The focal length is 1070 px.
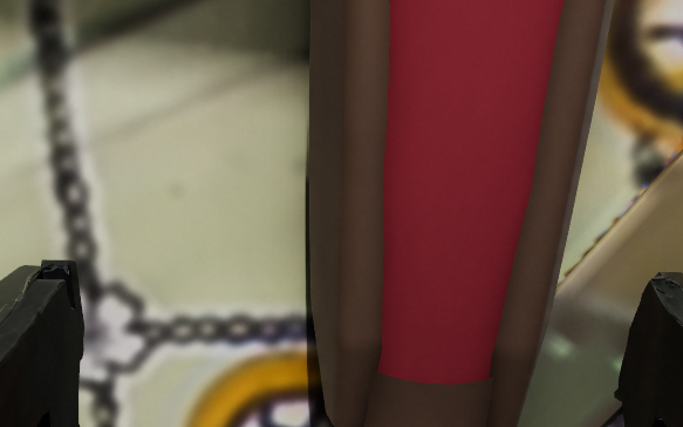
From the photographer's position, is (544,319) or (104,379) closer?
(544,319)

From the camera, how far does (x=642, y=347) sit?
9.7 centimetres

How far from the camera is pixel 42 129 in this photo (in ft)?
0.41

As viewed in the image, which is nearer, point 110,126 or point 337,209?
point 337,209

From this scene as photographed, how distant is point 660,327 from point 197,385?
6.5 cm

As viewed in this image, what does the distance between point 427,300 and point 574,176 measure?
0.02 m

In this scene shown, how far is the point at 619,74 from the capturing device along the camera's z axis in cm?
12.4

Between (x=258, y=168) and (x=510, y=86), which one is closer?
(x=510, y=86)

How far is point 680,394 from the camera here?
8.7cm

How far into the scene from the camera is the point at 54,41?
0.12 meters

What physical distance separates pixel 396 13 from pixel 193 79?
3.6 centimetres

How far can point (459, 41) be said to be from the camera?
0.10m

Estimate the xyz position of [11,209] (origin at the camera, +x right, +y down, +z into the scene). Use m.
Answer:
(-0.040, 0.000, 0.129)

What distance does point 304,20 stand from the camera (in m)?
0.12

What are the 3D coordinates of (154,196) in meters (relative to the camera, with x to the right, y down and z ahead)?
(-0.023, -0.002, 0.129)

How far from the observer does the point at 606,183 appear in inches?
5.05

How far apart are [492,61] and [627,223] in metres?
0.04

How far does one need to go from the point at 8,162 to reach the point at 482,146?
2.37 inches

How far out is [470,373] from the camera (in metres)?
0.11

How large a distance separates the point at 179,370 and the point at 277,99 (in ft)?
0.12

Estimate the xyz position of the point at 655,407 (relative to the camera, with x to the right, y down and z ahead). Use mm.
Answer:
(27, 17, 93)
